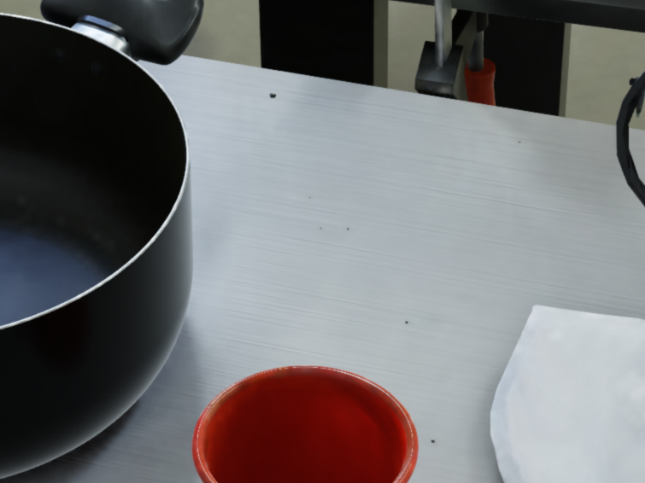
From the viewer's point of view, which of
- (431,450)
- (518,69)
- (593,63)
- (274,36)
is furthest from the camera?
(593,63)

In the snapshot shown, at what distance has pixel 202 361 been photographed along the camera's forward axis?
1072 mm

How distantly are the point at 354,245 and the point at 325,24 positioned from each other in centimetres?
27.7

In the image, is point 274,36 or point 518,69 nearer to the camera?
point 274,36

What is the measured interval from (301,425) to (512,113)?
1.037ft

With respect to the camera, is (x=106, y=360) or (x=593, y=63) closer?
(x=106, y=360)

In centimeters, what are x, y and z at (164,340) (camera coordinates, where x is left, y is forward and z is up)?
(7.0, 101.7, -4.4)

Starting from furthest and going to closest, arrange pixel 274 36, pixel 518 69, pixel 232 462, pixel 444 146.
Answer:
pixel 518 69
pixel 274 36
pixel 444 146
pixel 232 462

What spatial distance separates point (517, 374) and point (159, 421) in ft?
0.536

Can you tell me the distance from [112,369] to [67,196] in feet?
0.596

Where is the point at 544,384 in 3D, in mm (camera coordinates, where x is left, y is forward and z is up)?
(-99, 1026, -64)

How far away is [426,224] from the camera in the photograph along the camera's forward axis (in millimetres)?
1151

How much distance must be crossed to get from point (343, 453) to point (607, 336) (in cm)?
14.5

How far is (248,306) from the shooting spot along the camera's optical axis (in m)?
1.102

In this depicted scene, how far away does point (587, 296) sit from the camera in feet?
3.639

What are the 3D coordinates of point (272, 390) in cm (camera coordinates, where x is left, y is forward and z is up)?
(2.1, 94.9, -6.2)

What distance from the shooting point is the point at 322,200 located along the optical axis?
1.166 metres

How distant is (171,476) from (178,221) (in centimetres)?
11.4

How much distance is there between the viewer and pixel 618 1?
1.225 metres

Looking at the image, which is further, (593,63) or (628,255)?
(593,63)

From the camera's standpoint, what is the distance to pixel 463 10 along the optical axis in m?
1.298

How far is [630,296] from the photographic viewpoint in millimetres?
1109

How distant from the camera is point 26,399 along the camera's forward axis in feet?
3.152
